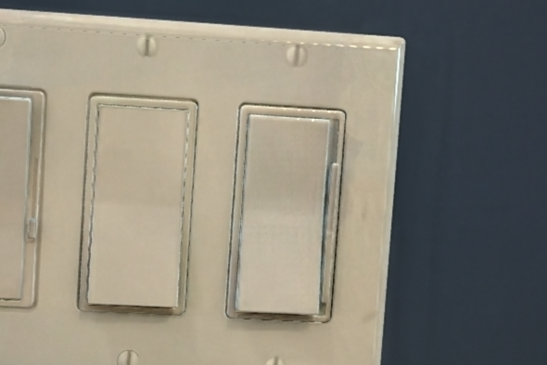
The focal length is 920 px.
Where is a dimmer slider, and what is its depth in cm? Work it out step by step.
Pixel: (329, 206)
Endpoints: (323, 302), (334, 163)
Span in the image = √((334 - 323)² + (302 - 163)²) = 139 px
Real span ≈ 4.3 cm
Depth = focal length · real span / span in the image = 920 · 4.3 / 139 = 28.5 cm
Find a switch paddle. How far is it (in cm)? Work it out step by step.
Pixel: (289, 258)
Endpoints: (276, 312), (288, 117)
Span in the image = √((288 - 276)² + (312 - 117)²) = 195 px
Real span ≈ 6.0 cm
Depth = focal length · real span / span in the image = 920 · 6.0 / 195 = 28.3 cm
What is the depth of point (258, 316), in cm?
28.8
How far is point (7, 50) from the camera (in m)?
0.278
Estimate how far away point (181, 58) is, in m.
0.281
